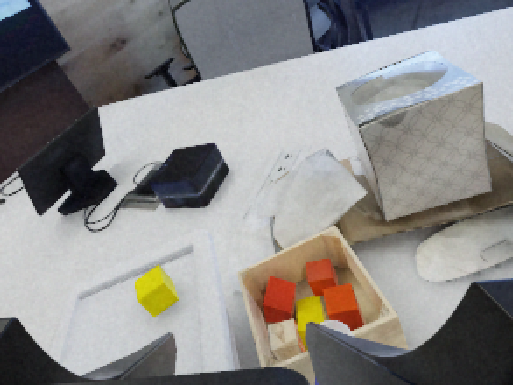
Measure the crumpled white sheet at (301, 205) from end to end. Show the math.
Actual size ≈ 12.4 cm
Edge pixels: (273, 229), (346, 169)
Size in the image = √((346 − 273)² + (229 − 169)²) = 94 px
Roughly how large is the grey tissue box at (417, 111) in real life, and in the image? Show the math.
Actual size ≈ 16.3 cm
Edge pixels: (401, 61), (447, 202)
Size in the image = √((447 − 401)² + (202 − 61)²) = 148 px
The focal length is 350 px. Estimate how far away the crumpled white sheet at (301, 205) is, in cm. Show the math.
Distance from the camera = focal length × actual size / size in the image = 350 × 12.4 / 94 = 46.2 cm
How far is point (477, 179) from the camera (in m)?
0.36
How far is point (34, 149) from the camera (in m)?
1.60
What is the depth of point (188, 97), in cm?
127.7
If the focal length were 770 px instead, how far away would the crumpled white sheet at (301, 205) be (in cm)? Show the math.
Distance from the camera = focal length × actual size / size in the image = 770 × 12.4 / 94 = 101.6 cm
